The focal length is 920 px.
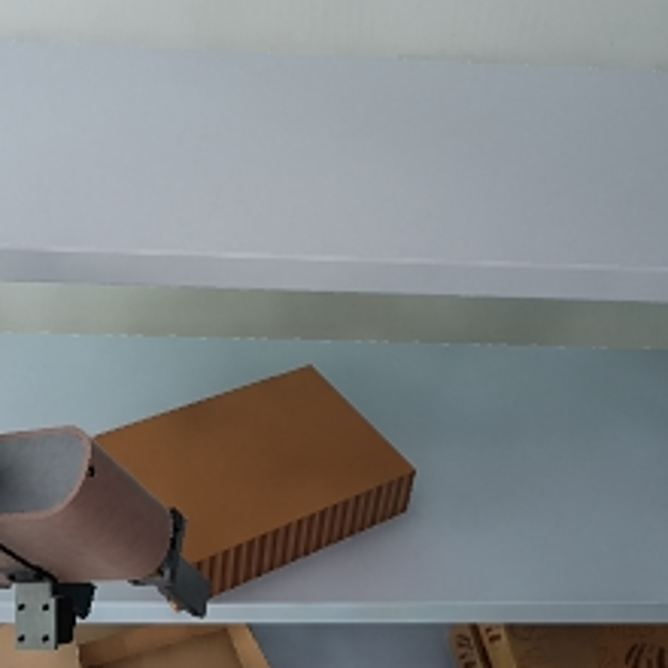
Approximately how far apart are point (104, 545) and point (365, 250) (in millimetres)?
290

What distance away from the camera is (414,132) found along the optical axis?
0.814 meters

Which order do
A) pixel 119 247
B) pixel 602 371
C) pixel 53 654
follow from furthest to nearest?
pixel 602 371 > pixel 53 654 > pixel 119 247

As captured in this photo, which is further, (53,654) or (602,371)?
(602,371)

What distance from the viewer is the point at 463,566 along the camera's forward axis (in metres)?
0.900

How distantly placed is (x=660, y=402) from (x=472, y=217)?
1.823ft

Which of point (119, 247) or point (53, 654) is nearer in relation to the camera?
point (119, 247)

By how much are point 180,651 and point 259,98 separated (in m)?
0.700

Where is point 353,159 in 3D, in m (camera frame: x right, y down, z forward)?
(0.015, -0.143, 0.757)

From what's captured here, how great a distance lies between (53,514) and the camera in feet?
1.340

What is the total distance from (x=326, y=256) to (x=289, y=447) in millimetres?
332

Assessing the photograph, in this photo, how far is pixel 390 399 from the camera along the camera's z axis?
108.7cm

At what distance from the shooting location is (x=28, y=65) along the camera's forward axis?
0.849 metres

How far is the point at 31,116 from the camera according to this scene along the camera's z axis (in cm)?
75.8

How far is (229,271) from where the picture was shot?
0.625 metres

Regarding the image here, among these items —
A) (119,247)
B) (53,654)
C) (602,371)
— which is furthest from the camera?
(602,371)

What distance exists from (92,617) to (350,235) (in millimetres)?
430

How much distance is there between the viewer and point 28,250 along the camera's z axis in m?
0.596

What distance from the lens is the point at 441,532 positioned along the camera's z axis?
3.052ft

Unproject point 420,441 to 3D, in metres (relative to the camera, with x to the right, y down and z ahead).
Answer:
(0.092, 0.118, 1.034)

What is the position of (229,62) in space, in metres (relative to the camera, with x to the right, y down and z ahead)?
(-0.106, -0.272, 0.908)

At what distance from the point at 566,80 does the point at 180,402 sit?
53.4cm
